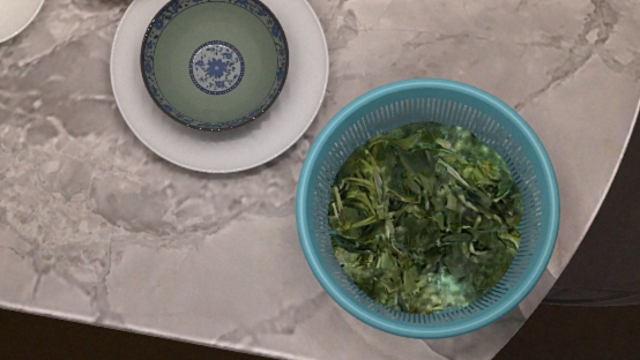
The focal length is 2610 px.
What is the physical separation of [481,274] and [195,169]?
0.314 meters

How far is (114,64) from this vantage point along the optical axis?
2.721 meters

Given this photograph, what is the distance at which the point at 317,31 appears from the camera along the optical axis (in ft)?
8.946

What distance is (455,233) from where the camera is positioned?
2.671m

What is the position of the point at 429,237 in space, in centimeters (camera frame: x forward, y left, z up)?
(268.0, -11.2, -5.9)

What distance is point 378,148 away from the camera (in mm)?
2706

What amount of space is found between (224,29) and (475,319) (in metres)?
0.412

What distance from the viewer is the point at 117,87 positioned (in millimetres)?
2717

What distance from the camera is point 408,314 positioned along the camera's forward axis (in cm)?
268.0

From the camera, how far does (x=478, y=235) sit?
8.743 feet

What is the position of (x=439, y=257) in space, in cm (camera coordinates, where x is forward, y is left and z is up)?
(268.0, -12.3, -8.0)

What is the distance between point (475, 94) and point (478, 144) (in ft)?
0.273

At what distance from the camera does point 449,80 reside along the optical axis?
264.9 cm

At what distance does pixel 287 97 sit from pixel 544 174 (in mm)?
290
